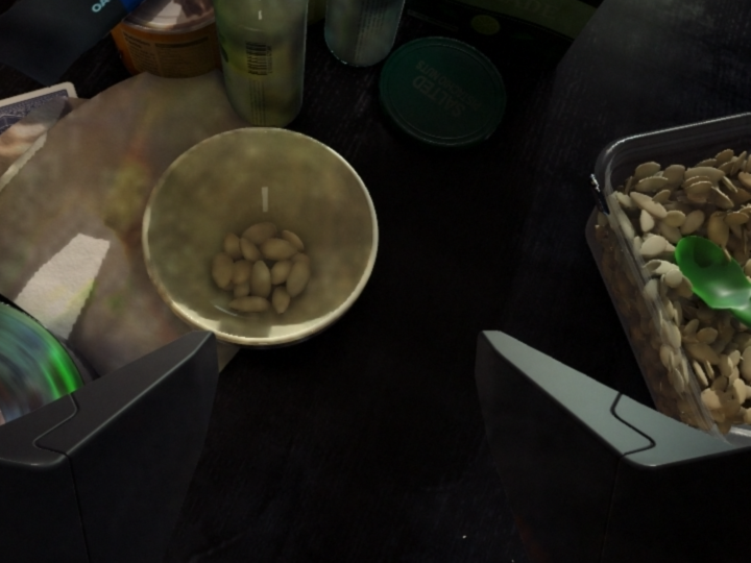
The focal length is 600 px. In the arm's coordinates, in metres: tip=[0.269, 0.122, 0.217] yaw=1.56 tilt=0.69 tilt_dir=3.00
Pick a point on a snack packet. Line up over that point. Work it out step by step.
Snack packet: pixel (54, 15)
Spot straight below the gripper: (305, 429)
Error right in the image ≈ -0.139 m
Error up in the image ≈ 0.205 m
Image right, in the arm's axes = (cos(yaw), sin(yaw)) = (cos(1.56), sin(1.56)) = (0.011, 1.000)
Image up, in the arm's axes = (-sin(yaw), cos(yaw)) = (-1.000, 0.011)
Move = error right × image right + error up × image up = -0.139 × (0.011, 1.000) + 0.205 × (-1.000, 0.011) = (-0.207, -0.137) m
Target = tip + move = (0.269, 0.122) + (-0.207, -0.137) = (0.062, -0.015) m
Length of the move = √((-0.207)² + (-0.137)²) = 0.248 m
Lined up already (within 0.02 m)? 0.248 ≥ 0.02, so no
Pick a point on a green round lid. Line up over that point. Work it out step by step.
Green round lid: pixel (451, 90)
Spot straight below the gripper: (305, 429)
Error right in the image ≈ 0.092 m
Error up in the image ≈ 0.221 m
Image right, in the arm's axes = (cos(yaw), sin(yaw)) = (cos(1.56), sin(1.56)) = (0.011, 1.000)
Image up, in the arm's axes = (-sin(yaw), cos(yaw)) = (-1.000, 0.011)
Move = error right × image right + error up × image up = 0.092 × (0.011, 1.000) + 0.221 × (-1.000, 0.011) = (-0.220, 0.094) m
Target = tip + move = (0.269, 0.122) + (-0.220, 0.094) = (0.049, 0.216) m
Length of the move = √((-0.220)² + 0.094²) = 0.239 m
Lined up already (within 0.02 m)? 0.239 ≥ 0.02, so no
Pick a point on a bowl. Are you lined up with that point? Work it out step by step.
Bowl: pixel (315, 205)
Spot straight below the gripper: (305, 429)
Error right in the image ≈ 0.002 m
Error up in the image ≈ 0.121 m
Image right, in the arm's axes = (cos(yaw), sin(yaw)) = (cos(1.56), sin(1.56)) = (0.011, 1.000)
Image up, in the arm's axes = (-sin(yaw), cos(yaw)) = (-1.000, 0.011)
Move = error right × image right + error up × image up = 0.002 × (0.011, 1.000) + 0.121 × (-1.000, 0.011) = (-0.121, 0.003) m
Target = tip + move = (0.269, 0.122) + (-0.121, 0.003) = (0.148, 0.125) m
Length of the move = √((-0.121)² + 0.003²) = 0.121 m
Lined up (within 0.02 m)? 0.121 ≥ 0.02, so no
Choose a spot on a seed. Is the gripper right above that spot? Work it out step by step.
Seed: pixel (262, 280)
Spot straight below the gripper: (305, 429)
Error right in the image ≈ -0.027 m
Error up in the image ≈ 0.080 m
Image right, in the arm's axes = (cos(yaw), sin(yaw)) = (cos(1.56), sin(1.56)) = (0.011, 1.000)
Image up, in the arm's axes = (-sin(yaw), cos(yaw)) = (-1.000, 0.011)
Move = error right × image right + error up × image up = -0.027 × (0.011, 1.000) + 0.080 × (-1.000, 0.011) = (-0.080, -0.026) m
Target = tip + move = (0.269, 0.122) + (-0.080, -0.026) = (0.189, 0.096) m
Length of the move = √((-0.080)² + (-0.026)²) = 0.084 m
Lined up (within 0.02 m)? 0.084 ≥ 0.02, so no
